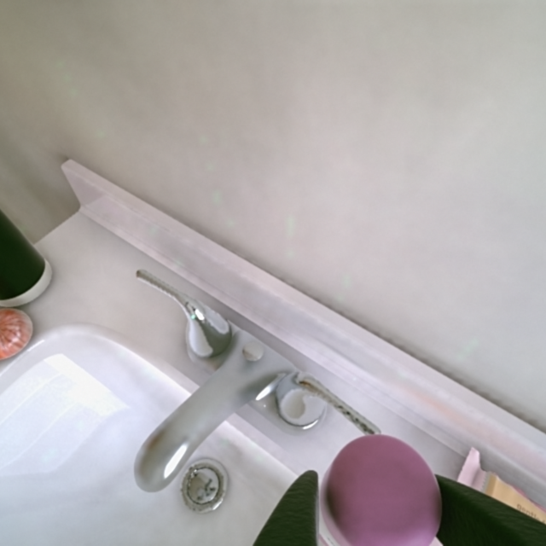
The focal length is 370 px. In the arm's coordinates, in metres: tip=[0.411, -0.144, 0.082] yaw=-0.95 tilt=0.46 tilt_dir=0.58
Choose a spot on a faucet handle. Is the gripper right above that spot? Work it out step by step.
Faucet handle: at (299, 406)
Where the gripper would land: (340, 503)
Error right in the image ≈ -0.018 m
Error up in the image ≈ 0.064 m
Image right, in the arm's axes = (cos(yaw), sin(yaw)) = (cos(-0.95), sin(-0.95)) = (0.582, -0.813)
Image up, in the arm's axes = (-sin(yaw), cos(yaw)) = (0.813, 0.582)
Move = error right × image right + error up × image up = -0.018 × (0.582, -0.813) + 0.064 × (0.813, 0.582) = (0.042, 0.052) m
New position = tip + move = (0.411, -0.144) + (0.042, 0.052) = (0.453, -0.092) m
Length of the move = √(0.042² + 0.052²) = 0.067 m
Lined up (within 0.02 m)? 0.067 ≥ 0.02, so no
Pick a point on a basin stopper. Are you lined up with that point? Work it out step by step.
Basin stopper: at (202, 490)
Where the gripper would land: (340, 503)
Error right in the image ≈ -0.119 m
Error up in the image ≈ 0.021 m
Image right, in the arm's axes = (cos(yaw), sin(yaw)) = (cos(-0.95), sin(-0.95)) = (0.582, -0.813)
Image up, in the arm's axes = (-sin(yaw), cos(yaw)) = (0.813, 0.582)
Move = error right × image right + error up × image up = -0.119 × (0.582, -0.813) + 0.021 × (0.813, 0.582) = (-0.052, 0.109) m
New position = tip + move = (0.411, -0.144) + (-0.052, 0.109) = (0.359, -0.035) m
Length of the move = √((-0.052)² + 0.109²) = 0.121 m
Lined up (within 0.02 m)? 0.121 ≥ 0.02, so no
